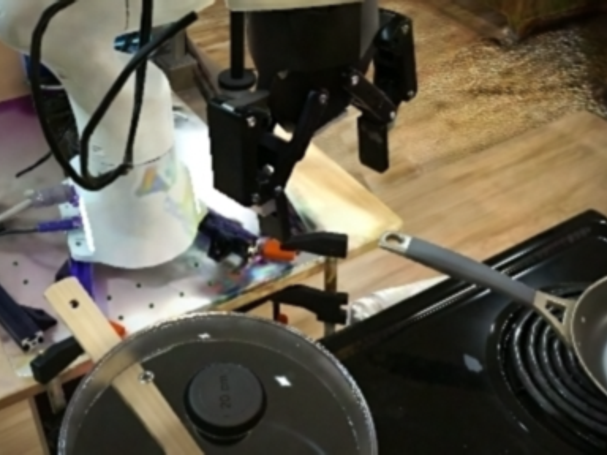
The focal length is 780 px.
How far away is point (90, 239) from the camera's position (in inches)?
37.21

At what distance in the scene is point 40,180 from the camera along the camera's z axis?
3.736ft

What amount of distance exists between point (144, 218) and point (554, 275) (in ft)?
1.53

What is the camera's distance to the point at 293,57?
399 mm

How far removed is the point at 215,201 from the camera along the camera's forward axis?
1112 mm

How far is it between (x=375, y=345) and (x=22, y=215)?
58.5 cm

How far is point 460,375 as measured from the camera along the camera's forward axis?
2.329 feet

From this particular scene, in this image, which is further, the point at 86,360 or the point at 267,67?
the point at 86,360

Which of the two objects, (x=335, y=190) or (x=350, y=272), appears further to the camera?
(x=350, y=272)

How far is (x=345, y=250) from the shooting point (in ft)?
3.31

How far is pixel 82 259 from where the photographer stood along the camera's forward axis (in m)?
0.96

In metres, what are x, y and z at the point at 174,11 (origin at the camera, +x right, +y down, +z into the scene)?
(-0.134, -0.225, 0.806)

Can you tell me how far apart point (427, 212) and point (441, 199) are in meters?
0.08

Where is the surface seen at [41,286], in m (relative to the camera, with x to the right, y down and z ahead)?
(-0.328, 0.074, 0.968)

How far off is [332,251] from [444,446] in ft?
1.31

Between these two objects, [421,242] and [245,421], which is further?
[421,242]

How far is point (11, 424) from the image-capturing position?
1748mm

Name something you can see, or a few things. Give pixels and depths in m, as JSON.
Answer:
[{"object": "wooden utensil", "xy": [92, 342], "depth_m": 0.566}, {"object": "stove burner coil", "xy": [550, 376], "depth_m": 0.691}]
